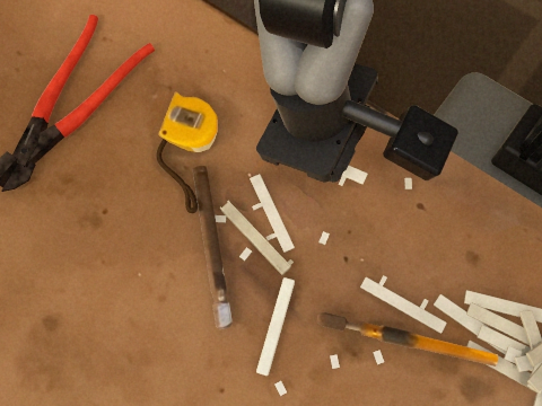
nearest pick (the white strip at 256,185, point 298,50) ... Point 298,50.
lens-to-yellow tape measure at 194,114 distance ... 0.60 m.
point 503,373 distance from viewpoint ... 0.53 m.
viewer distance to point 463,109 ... 1.27 m.
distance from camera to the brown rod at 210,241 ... 0.57 m.
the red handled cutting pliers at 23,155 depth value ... 0.61 m.
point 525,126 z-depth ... 1.16 m.
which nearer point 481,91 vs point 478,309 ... Point 478,309.
